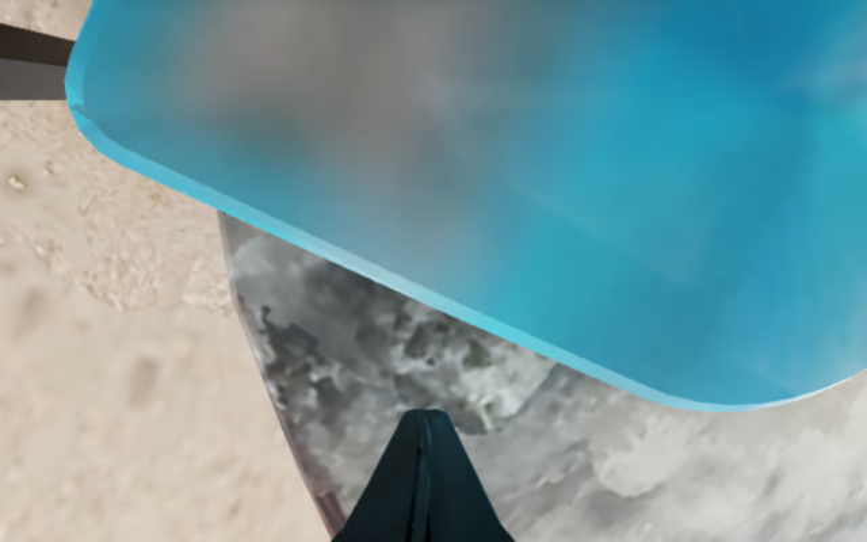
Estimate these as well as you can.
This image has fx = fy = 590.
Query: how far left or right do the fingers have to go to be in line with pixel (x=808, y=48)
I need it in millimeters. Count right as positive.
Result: +83
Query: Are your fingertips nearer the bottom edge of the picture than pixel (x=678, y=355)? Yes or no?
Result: Yes.
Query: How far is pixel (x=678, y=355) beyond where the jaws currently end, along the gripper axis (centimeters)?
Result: 3.8
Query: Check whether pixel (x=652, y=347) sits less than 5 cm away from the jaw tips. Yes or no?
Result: No.
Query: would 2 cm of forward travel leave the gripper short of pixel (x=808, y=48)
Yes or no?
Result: Yes.
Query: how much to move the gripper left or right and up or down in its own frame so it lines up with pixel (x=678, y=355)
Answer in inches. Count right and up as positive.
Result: [+2.4, -0.5]
